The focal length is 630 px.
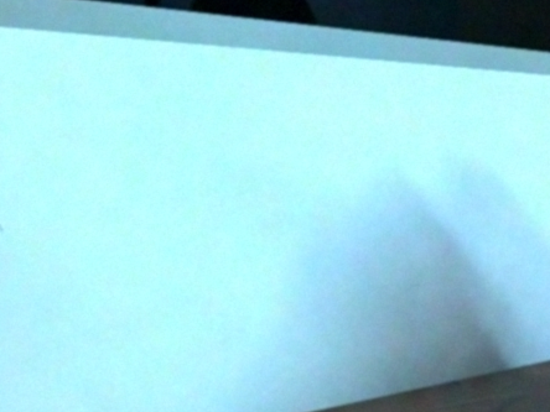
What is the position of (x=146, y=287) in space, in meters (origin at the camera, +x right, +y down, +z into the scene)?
(-0.109, 0.071, 0.554)

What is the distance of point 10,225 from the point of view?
506 mm

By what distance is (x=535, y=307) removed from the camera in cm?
74.4

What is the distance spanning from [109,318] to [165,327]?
1.90 inches

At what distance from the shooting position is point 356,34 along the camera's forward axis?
0.604m

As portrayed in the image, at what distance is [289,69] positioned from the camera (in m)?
0.565

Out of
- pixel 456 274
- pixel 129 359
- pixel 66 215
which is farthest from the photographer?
pixel 456 274

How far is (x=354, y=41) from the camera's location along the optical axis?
0.605 metres

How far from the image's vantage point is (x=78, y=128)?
0.510 metres

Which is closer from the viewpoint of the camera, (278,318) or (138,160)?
(138,160)

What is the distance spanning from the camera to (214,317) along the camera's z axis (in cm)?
58.3

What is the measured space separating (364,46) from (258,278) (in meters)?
0.247

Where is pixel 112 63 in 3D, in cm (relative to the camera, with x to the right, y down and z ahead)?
(-12.5, -11.0, 51.0)

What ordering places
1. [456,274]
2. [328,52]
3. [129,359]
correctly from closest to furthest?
1. [129,359]
2. [328,52]
3. [456,274]

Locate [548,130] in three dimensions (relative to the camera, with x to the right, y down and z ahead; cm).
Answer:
(31.6, -8.8, 69.6)

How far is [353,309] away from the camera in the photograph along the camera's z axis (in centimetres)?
64.0

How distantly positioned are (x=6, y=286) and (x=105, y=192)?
0.103m

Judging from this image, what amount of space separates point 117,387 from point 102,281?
99 millimetres

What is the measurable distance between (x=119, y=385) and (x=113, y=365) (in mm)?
20

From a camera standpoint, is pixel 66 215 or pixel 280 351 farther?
pixel 280 351

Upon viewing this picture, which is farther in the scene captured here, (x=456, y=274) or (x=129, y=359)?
(x=456, y=274)

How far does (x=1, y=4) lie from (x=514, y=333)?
2.064 ft

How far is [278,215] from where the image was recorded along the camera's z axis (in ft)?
1.929
